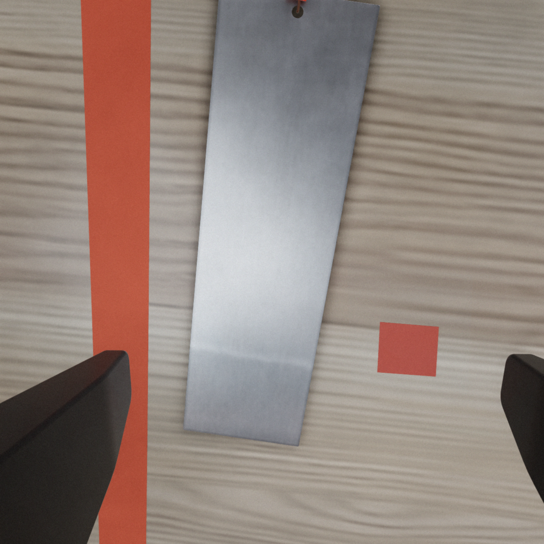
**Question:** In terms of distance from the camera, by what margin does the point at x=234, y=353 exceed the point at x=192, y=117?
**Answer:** 0.028 meters

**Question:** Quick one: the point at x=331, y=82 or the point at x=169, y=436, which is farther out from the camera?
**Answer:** the point at x=169, y=436

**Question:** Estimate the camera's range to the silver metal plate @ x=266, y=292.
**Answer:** 0.191 meters

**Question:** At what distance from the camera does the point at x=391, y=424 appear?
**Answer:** 0.211 meters

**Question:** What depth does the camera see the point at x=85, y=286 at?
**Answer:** 0.197 meters

